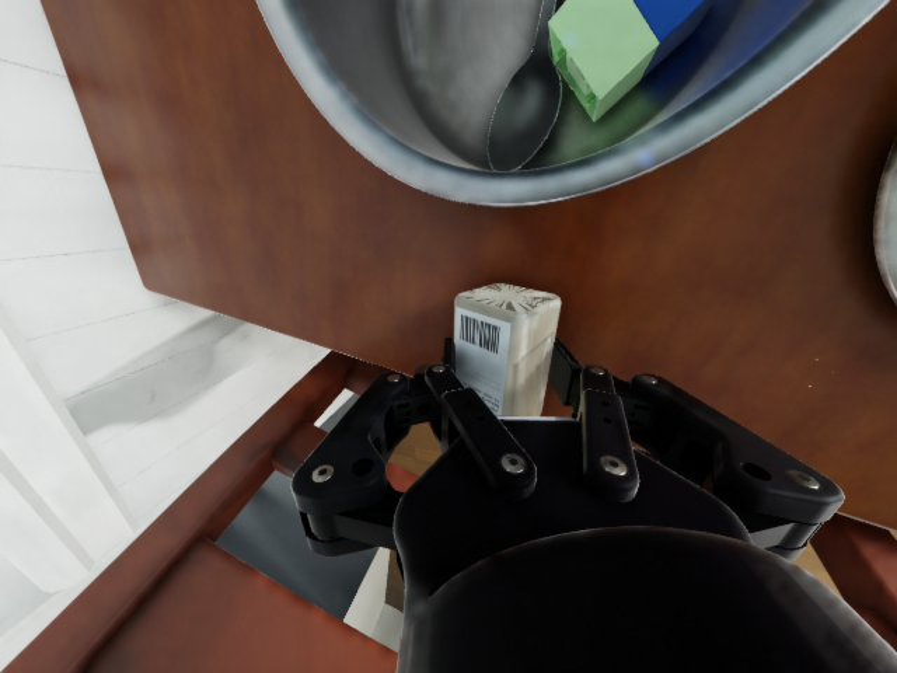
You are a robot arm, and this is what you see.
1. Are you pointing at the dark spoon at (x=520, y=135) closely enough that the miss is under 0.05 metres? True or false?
False.
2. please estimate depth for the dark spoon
0.132 metres.
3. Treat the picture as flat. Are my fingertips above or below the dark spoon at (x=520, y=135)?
Below.
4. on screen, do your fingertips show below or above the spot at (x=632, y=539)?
Above.
